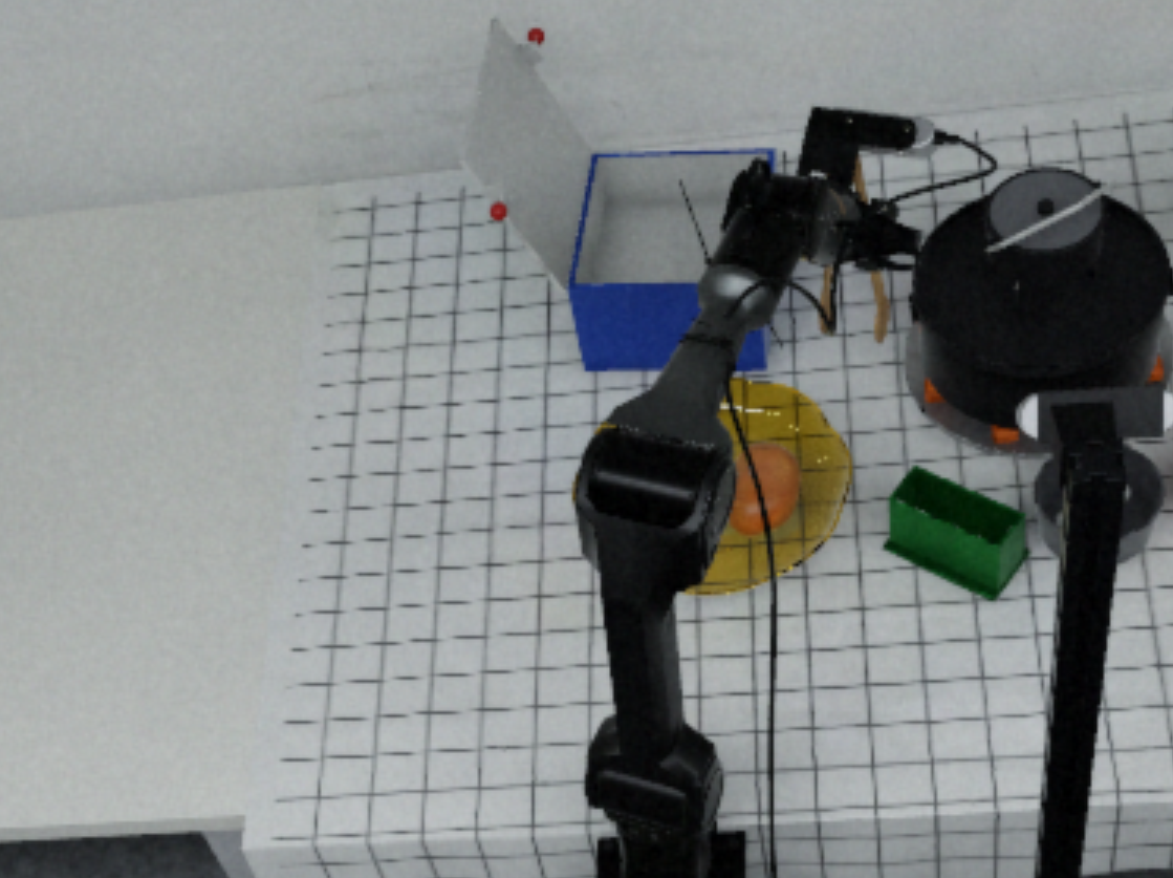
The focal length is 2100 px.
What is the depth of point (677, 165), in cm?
202.0
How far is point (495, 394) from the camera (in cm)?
204.7
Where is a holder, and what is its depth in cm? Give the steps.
Position in the image: (922, 527)
Edge pixels: (886, 498), (1022, 565)
Span in pixels = √((1022 − 886)² + (565 − 498)²) = 152 px
True span ≈ 13.1 cm
Distance = focal length × true span ÷ span in pixels = 2100 × 13.1 ÷ 152 = 181.0 cm
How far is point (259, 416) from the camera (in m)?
2.093
